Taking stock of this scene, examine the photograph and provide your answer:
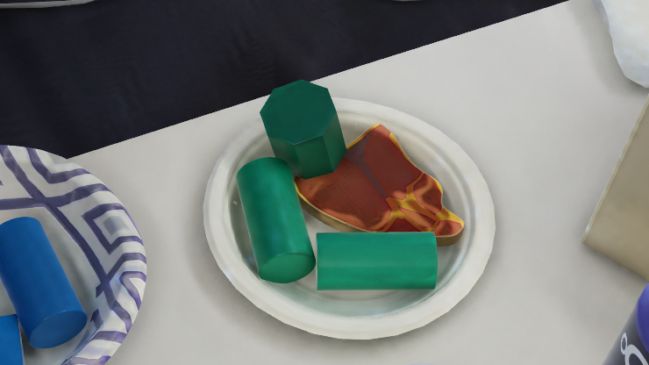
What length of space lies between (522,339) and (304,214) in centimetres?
13.1

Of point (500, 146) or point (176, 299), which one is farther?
point (500, 146)

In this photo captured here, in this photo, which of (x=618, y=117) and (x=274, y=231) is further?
(x=618, y=117)

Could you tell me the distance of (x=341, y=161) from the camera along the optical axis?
65.2cm

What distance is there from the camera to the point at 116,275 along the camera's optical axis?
1.915ft

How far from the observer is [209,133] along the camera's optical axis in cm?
67.6

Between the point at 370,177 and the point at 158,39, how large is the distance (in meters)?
1.119

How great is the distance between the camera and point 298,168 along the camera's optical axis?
25.07 inches

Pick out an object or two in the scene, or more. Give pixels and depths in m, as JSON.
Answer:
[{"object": "blue cylinder", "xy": [23, 284], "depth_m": 0.576}, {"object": "green octagonal block", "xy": [298, 136], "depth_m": 0.618}, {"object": "green cylinder", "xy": [267, 198], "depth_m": 0.613}]

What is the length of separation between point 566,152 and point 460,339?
14.2 centimetres

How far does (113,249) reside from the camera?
1.942ft

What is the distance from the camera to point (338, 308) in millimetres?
610

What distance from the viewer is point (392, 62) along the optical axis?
0.718 meters

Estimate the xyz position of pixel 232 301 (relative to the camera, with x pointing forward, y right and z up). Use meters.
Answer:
(0.615, -0.047, -0.060)

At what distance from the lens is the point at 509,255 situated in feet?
2.115

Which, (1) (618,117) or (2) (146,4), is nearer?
(1) (618,117)

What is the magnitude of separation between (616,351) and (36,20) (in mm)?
1366

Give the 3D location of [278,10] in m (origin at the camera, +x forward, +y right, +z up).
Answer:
(1.767, -0.067, 0.252)
